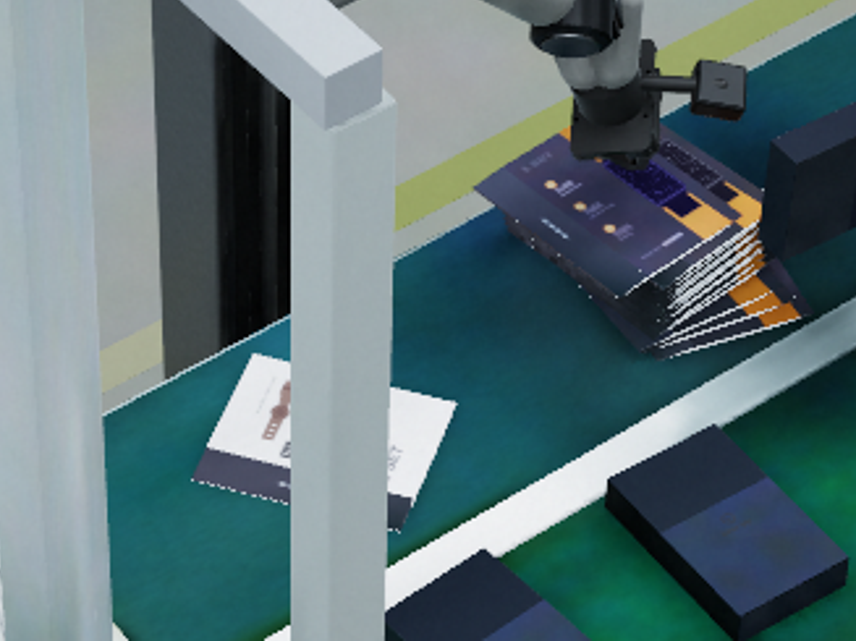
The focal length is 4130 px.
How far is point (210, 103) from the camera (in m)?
3.621
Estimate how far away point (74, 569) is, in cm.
285.1
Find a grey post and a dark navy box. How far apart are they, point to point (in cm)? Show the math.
Grey post: at (354, 422), depth: about 240.4 cm
Dark navy box: at (710, 498), depth: about 322.3 cm
Gap in the image plane: about 26.6 cm
Depth gap = 322.3 - 240.4 = 81.9 cm
Straight-line distance = sqrt(gap in the image plane^2 + depth gap^2) = sqrt(26.6^2 + 81.9^2) = 86.1 cm
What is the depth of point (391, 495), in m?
3.243
